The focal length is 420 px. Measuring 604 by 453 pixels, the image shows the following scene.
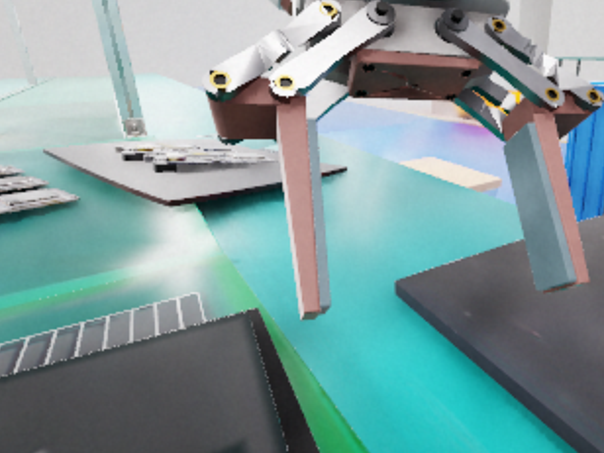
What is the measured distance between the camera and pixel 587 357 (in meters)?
0.185

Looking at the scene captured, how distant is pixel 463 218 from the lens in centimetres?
39.8

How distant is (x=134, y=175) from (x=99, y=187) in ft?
0.141

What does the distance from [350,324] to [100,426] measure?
5.51 inches

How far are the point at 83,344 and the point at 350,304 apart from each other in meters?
0.147

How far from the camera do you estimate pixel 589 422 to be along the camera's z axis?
15.3cm

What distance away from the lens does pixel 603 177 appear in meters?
0.954

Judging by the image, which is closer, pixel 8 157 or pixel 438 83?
pixel 438 83

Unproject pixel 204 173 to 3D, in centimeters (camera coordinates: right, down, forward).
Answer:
(-10.9, -6.7, 56.2)

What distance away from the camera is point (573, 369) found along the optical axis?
0.180 metres

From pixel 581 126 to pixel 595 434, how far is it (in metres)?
1.118

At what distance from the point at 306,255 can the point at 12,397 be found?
0.139m

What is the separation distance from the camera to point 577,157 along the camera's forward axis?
40.21 inches

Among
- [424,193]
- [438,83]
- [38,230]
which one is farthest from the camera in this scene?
[424,193]

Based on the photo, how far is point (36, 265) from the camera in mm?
366

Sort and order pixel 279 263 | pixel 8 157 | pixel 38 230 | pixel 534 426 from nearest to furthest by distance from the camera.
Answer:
1. pixel 534 426
2. pixel 279 263
3. pixel 38 230
4. pixel 8 157

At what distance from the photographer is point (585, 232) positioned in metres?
0.313

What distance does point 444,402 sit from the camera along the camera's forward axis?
0.198 meters

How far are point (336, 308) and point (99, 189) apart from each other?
1.231 ft

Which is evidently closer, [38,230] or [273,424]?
[273,424]

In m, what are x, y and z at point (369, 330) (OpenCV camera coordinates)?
(0.045, 0.064, 0.259)

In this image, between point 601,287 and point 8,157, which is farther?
point 8,157

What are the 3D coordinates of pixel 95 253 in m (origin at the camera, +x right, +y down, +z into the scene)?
(-0.151, 0.020, 0.375)
